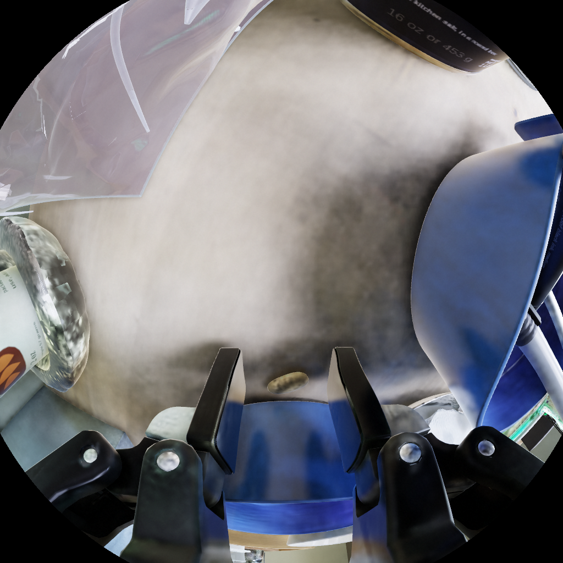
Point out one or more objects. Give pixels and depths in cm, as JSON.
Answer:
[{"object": "grey marker", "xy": [522, 349], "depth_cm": 4.3}, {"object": "small glass dish", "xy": [51, 267], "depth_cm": 5.0}, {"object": "blue bowl", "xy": [453, 266], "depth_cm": 4.4}, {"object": "peanut", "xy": [290, 382], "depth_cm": 7.9}]

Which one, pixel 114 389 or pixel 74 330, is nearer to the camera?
pixel 74 330

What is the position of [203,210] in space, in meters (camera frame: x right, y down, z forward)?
(-0.024, -0.022, 0.063)

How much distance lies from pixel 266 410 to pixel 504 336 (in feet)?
0.27

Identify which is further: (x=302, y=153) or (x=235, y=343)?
(x=235, y=343)

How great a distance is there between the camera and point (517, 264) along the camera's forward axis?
23 millimetres

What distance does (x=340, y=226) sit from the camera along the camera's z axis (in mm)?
65

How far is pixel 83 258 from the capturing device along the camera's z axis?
68 mm

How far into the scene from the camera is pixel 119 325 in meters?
0.08

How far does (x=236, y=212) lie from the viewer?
64 mm

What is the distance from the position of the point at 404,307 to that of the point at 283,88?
87 millimetres

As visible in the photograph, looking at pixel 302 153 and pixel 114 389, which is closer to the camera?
pixel 302 153

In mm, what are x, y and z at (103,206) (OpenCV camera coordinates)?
(-68, -29, 61)

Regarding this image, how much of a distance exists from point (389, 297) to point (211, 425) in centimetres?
6.8

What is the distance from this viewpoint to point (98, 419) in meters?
0.11

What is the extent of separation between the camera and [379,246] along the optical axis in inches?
2.63

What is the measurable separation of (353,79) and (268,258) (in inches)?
2.72

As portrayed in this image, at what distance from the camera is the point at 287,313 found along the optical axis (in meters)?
0.07
